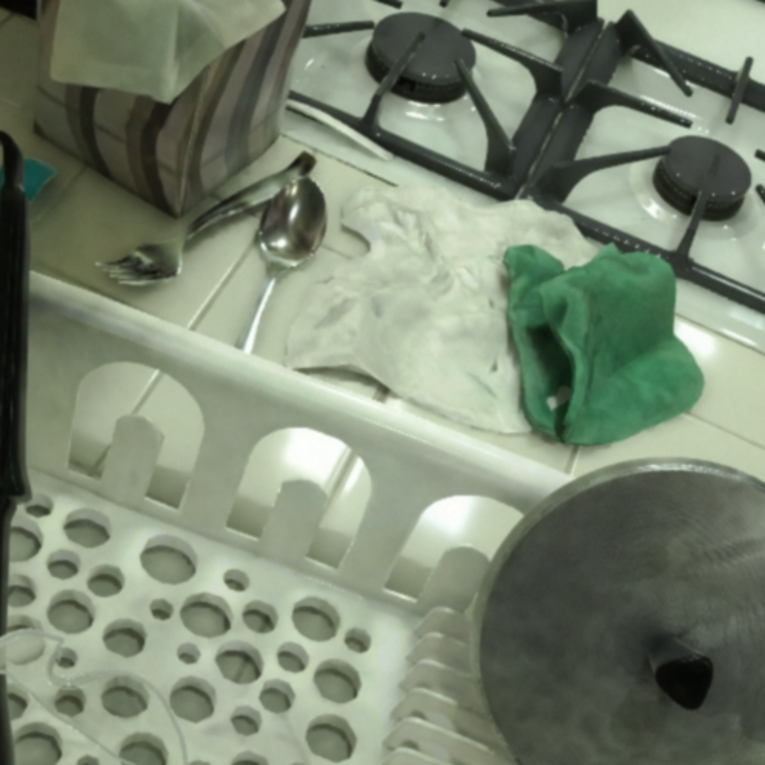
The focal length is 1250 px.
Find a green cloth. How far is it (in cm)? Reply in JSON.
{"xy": [630, 337], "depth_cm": 74.9}
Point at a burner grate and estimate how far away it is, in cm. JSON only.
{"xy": [621, 40], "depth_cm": 98.2}
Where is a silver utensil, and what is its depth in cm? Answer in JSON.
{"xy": [293, 234], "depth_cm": 75.2}
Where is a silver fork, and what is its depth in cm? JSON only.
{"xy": [257, 193], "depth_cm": 76.0}
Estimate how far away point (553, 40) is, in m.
1.002
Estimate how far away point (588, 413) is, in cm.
71.4
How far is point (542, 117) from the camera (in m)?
0.897
